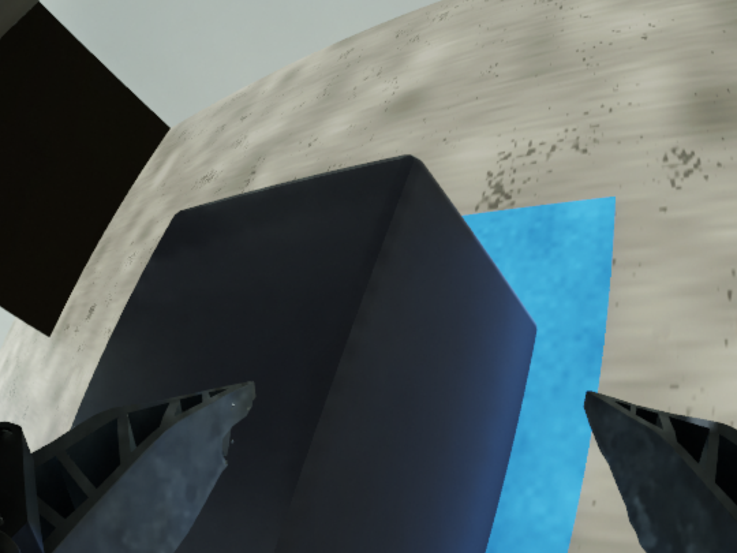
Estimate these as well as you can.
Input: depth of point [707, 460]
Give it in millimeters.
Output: 64 mm
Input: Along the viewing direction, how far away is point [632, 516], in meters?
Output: 0.080 m
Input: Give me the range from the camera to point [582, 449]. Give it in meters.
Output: 0.202 m
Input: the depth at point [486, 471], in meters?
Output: 0.197 m
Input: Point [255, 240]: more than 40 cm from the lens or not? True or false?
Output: False
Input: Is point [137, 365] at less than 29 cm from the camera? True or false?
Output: True
